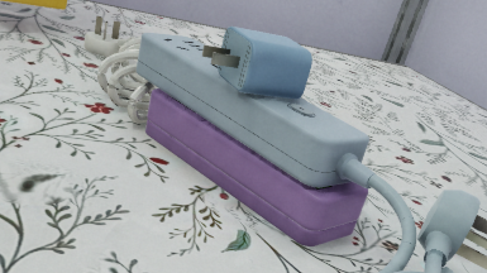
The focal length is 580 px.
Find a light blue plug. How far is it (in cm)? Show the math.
Location: (266, 60)
Endpoints: (202, 52), (309, 73)
Size in pixels = sqrt((309 - 202)**2 + (73 - 52)**2) = 109 px
True size ~ 6.0 cm
Distance = focal length * true size / size in pixels = 580 * 6.0 / 109 = 31.9 cm
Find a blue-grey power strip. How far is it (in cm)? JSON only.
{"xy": [313, 148], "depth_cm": 29.2}
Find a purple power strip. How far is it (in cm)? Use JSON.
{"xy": [295, 218], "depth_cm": 30.6}
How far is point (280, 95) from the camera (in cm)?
32.7
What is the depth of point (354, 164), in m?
0.299
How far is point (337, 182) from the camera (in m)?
0.310
